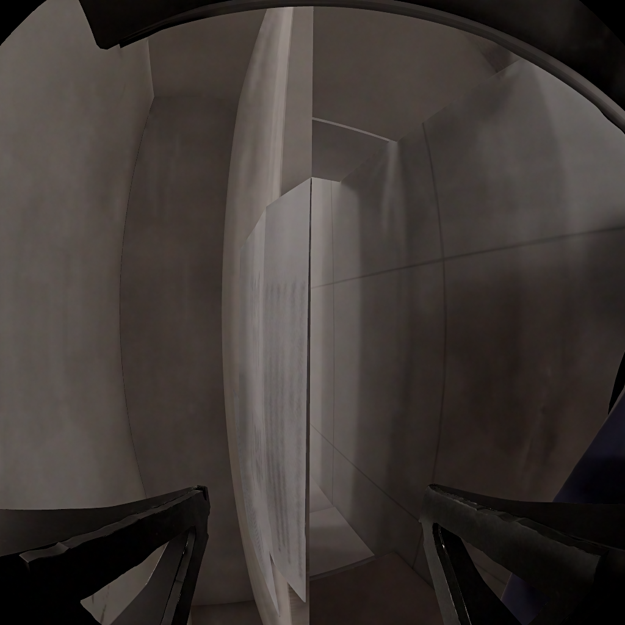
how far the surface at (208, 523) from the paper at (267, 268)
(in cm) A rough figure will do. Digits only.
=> 71
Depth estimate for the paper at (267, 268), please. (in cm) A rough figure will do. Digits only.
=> 12
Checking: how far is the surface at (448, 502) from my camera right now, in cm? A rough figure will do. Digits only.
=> 5
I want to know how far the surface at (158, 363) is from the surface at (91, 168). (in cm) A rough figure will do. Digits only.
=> 38
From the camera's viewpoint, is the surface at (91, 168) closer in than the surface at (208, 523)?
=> Yes
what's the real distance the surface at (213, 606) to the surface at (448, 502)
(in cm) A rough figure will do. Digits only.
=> 104
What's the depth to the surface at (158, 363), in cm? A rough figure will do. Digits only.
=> 50
